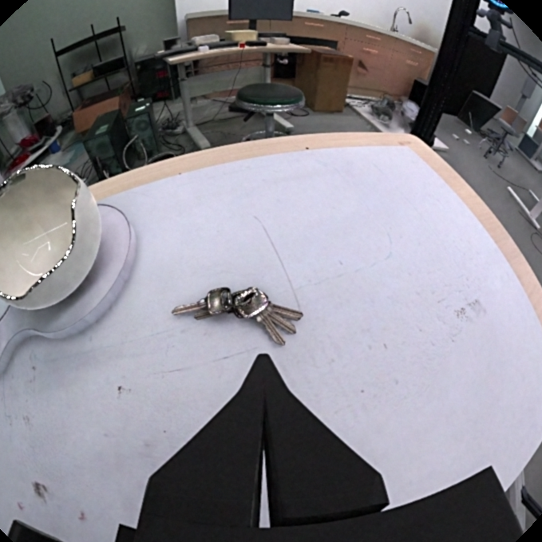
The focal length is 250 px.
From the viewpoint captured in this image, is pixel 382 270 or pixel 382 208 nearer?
pixel 382 270

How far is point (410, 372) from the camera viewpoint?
178 mm

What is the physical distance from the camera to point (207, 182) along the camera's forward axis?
29.0 cm

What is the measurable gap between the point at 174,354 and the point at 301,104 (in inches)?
44.30

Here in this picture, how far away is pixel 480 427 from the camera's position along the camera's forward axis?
145mm

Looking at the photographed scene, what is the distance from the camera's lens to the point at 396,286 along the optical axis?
0.222 m

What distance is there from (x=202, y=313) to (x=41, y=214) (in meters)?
0.223

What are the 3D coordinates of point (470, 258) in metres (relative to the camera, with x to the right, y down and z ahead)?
(0.253, -0.018, 0.249)

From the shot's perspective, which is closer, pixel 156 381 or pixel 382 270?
pixel 156 381

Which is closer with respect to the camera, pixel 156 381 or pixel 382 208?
pixel 156 381

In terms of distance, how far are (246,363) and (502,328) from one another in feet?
0.947

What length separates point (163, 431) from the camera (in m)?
0.147

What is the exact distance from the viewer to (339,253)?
0.239 metres

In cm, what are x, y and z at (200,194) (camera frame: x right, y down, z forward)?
(-8.2, -9.0, 27.7)

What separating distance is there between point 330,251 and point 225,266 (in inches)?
3.98

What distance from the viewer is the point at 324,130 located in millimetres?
1563

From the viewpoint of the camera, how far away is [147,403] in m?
0.157
